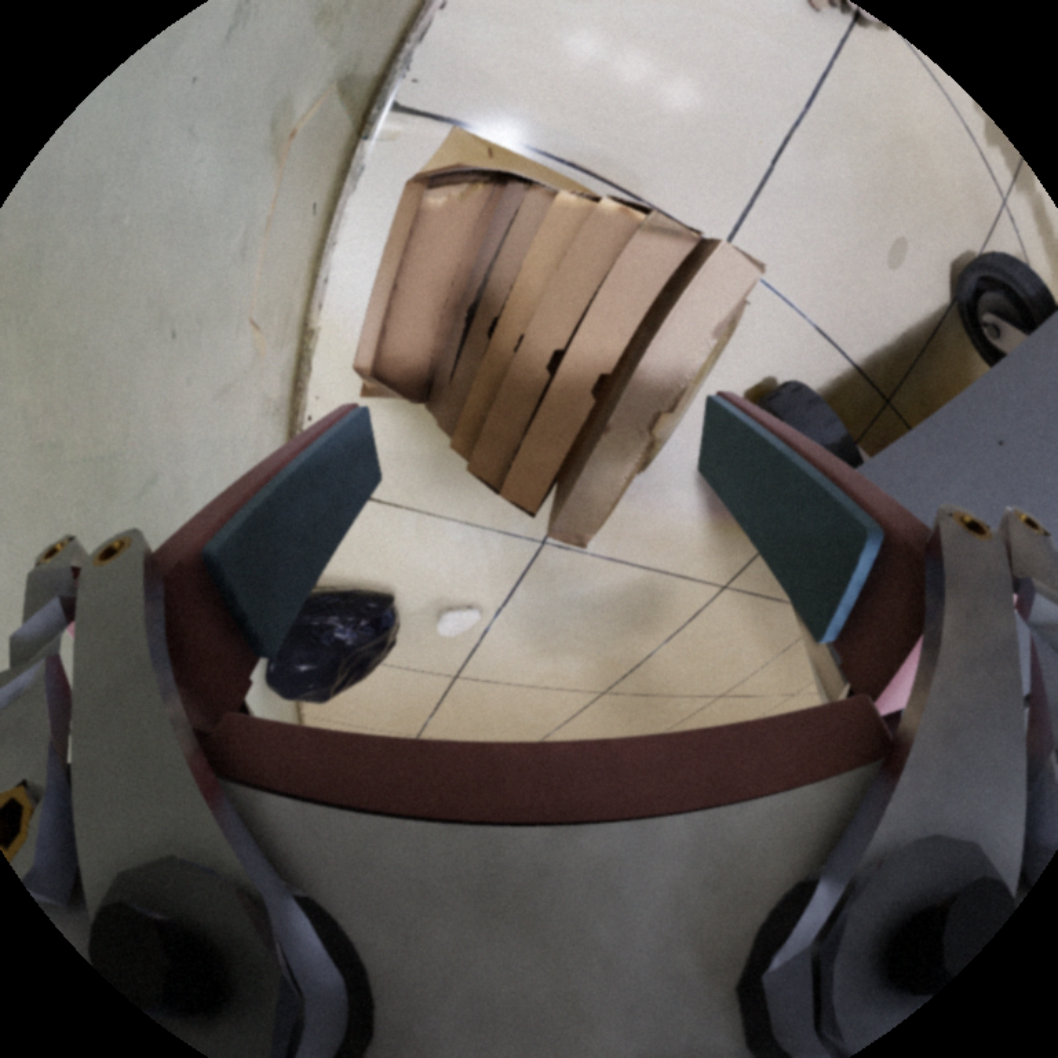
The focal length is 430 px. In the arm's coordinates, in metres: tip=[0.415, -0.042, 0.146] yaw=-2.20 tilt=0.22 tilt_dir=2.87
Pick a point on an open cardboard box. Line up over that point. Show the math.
Open cardboard box: at (619, 291)
Going straight down, the gripper lands at: (511, 294)
Gap right in the picture ≈ 0.048 m
Gap up in the picture ≈ 0.011 m
Picture right, in the arm's axes = (cos(yaw), sin(yaw)) = (cos(-2.20), sin(-2.20)) = (-0.589, -0.808)
Picture up, in the arm's axes = (-sin(yaw), cos(yaw)) = (0.808, -0.589)
Move = gap right × picture right + gap up × picture up = 0.048 × (-0.589, -0.808) + 0.011 × (0.808, -0.589) = (-0.019, -0.045) m
Goal = tip + move = (0.415, -0.042) + (-0.019, -0.045) = (0.396, -0.087) m
Length of the move = √((-0.019)² + (-0.045)²) = 0.049 m
Lined up before moving (within 0.02 m)? 0.049 ≥ 0.02, so no
